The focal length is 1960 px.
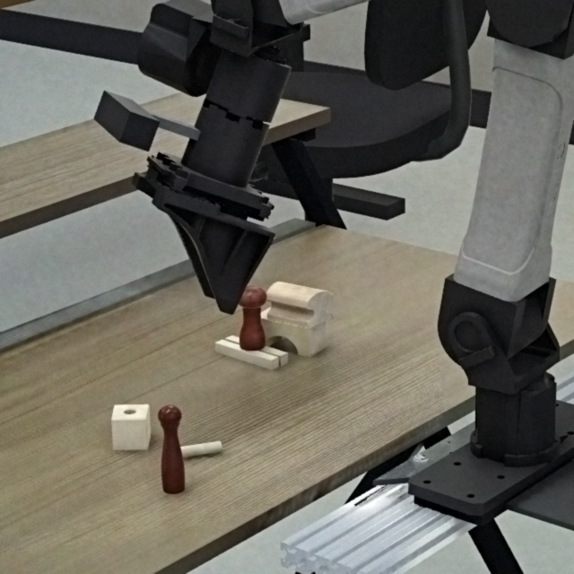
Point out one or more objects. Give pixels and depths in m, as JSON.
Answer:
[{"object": "dark red wooden peg", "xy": [175, 459], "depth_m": 1.509}, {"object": "light wooden block", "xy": [134, 432], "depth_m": 1.590}, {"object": "wooden round-topped block", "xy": [283, 300], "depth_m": 1.772}]

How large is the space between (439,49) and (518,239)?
79.07 inches

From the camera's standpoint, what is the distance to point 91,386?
5.663ft

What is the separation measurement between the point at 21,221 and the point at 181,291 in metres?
0.238

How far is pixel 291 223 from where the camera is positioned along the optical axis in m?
2.145

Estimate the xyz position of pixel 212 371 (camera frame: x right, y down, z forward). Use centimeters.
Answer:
(-6.7, 7.6, 175.1)

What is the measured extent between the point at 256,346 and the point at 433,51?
1.717m

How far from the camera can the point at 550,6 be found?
1350 millimetres

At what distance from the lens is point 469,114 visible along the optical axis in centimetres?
340.1

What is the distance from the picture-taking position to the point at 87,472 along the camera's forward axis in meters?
1.560

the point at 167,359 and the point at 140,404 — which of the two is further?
the point at 167,359

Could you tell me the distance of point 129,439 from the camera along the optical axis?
5.223ft

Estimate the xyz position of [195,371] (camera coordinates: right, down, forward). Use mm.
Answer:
(-82, 76, 1752)

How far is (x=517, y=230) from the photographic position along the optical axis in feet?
4.736

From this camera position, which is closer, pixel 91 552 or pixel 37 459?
pixel 91 552

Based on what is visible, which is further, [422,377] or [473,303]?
[422,377]

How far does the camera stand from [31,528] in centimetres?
147.0

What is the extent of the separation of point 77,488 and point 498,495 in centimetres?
33.0
